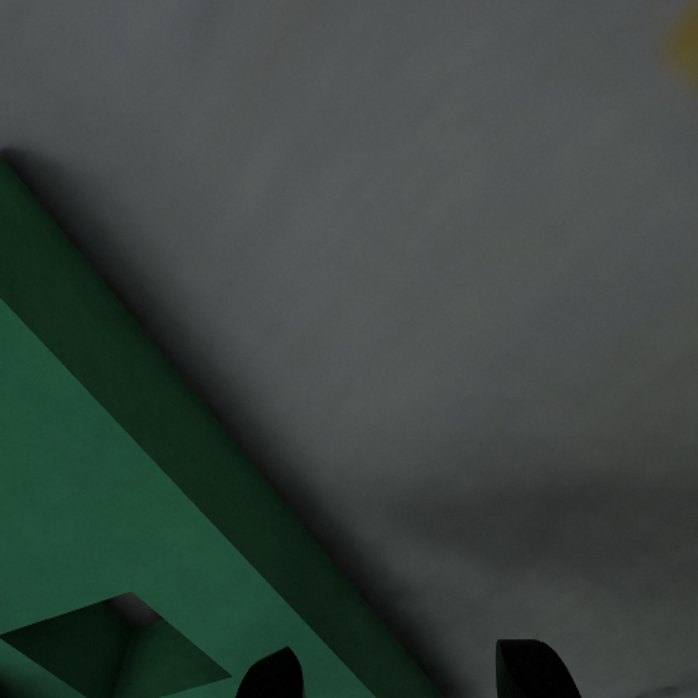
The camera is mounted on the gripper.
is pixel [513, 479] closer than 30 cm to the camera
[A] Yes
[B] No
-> A
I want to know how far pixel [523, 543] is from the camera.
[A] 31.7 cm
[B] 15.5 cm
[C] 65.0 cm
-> B
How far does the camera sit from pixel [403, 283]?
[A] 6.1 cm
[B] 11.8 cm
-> B
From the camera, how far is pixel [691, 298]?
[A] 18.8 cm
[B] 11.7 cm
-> B
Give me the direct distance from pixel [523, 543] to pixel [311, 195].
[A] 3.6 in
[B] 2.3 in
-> A
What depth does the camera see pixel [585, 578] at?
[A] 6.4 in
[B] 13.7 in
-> A
